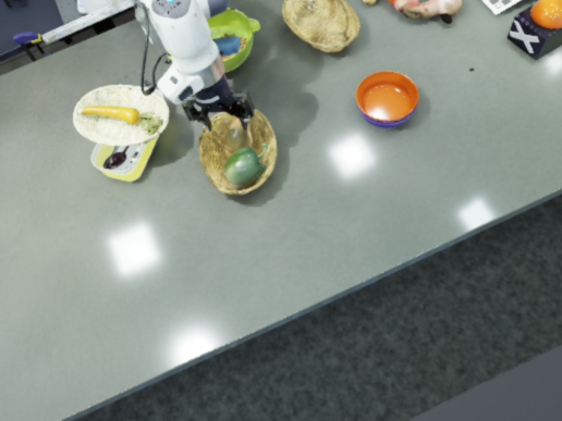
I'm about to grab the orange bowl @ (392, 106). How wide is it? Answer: ~0.14m.
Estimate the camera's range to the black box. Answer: ~1.18m.
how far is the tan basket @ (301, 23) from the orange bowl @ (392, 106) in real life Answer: ~0.36m.
